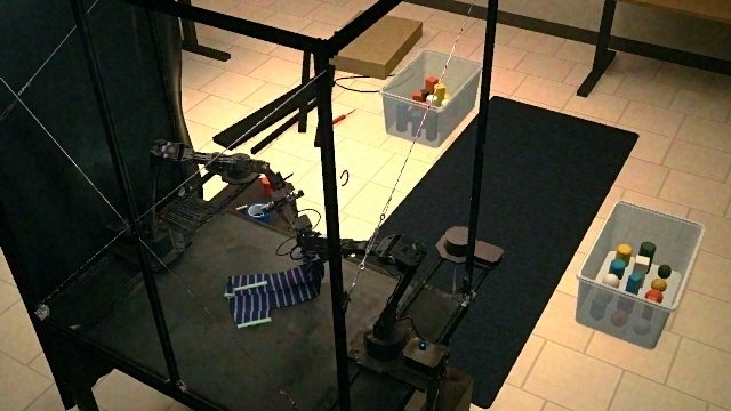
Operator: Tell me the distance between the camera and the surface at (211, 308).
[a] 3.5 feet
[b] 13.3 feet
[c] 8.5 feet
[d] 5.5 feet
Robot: [c]
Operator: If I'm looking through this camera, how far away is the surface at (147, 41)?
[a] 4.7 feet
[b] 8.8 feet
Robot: [b]
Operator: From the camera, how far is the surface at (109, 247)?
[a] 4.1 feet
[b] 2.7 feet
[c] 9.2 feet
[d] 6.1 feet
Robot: [c]
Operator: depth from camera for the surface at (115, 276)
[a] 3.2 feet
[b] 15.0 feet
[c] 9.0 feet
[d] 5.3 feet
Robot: [c]
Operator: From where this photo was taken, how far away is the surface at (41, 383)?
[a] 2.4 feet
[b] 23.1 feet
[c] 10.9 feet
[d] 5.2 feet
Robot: [c]
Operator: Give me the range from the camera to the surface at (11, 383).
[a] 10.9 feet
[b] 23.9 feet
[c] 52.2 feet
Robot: [a]
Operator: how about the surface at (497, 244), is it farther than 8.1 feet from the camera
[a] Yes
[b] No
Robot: [a]
